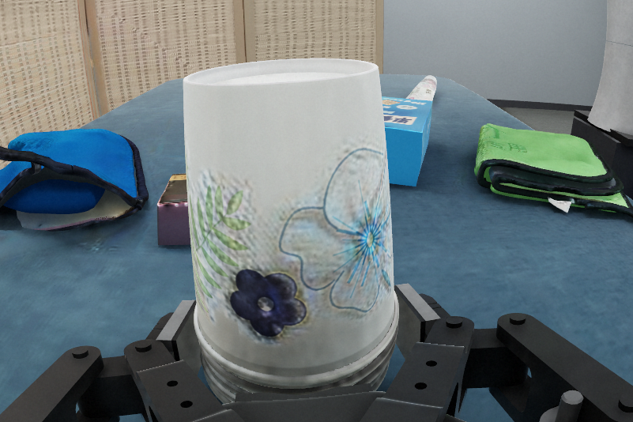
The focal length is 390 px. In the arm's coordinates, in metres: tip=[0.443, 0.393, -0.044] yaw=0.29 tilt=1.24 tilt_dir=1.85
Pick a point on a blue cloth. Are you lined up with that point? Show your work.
Blue cloth: at (96, 189)
Spot straight below the gripper: (298, 369)
Error right in the image ≈ -0.154 m
Error up in the image ≈ 0.155 m
Image right, in the arm's axes = (cos(yaw), sin(yaw)) = (cos(0.29), sin(0.29)) = (0.958, 0.286)
Image up, in the arm's axes = (-sin(yaw), cos(yaw)) = (-0.286, 0.958)
Move = error right * image right + error up * image up = -0.154 * (0.958, 0.286) + 0.155 * (-0.286, 0.958) = (-0.192, 0.104) m
Target = tip + move = (0.443, 0.393) + (-0.192, 0.104) = (0.251, 0.497) m
Distance to move = sqrt((-0.192)^2 + 0.104^2) = 0.218 m
Lined up (within 0.02 m)? 0.218 >= 0.02, so no
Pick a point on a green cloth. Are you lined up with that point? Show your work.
Green cloth: at (558, 161)
Spot straight below the gripper: (298, 369)
Error right in the image ≈ 0.244 m
Error up in the image ≈ 0.156 m
Image right, in the arm's axes = (cos(yaw), sin(yaw)) = (cos(0.29), sin(0.29)) = (0.958, 0.286)
Image up, in the arm's axes = (-sin(yaw), cos(yaw)) = (-0.286, 0.958)
Move = error right * image right + error up * image up = 0.244 * (0.958, 0.286) + 0.156 * (-0.286, 0.958) = (0.189, 0.219) m
Target = tip + move = (0.443, 0.393) + (0.189, 0.219) = (0.632, 0.612) m
Distance to move = sqrt(0.189^2 + 0.219^2) = 0.289 m
Lined up (within 0.02 m)? 0.289 >= 0.02, so no
